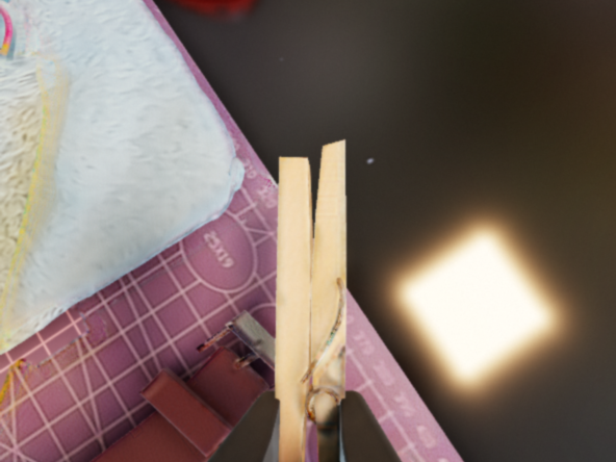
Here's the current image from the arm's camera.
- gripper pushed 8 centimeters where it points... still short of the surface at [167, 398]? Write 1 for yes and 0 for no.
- 0
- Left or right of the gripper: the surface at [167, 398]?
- Left
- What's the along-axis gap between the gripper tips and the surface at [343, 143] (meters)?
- 0.017 meters
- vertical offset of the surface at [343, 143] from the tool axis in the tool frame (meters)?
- Up by 0.041 meters
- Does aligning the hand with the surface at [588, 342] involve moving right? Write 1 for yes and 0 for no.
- 1
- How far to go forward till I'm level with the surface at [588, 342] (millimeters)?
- 71 millimeters
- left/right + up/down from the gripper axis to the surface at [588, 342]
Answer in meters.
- Right by 0.076 meters, down by 0.038 meters
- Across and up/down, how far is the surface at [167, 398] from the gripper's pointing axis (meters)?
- Left by 0.041 meters, down by 0.044 meters
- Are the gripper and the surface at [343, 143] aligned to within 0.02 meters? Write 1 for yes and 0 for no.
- 0
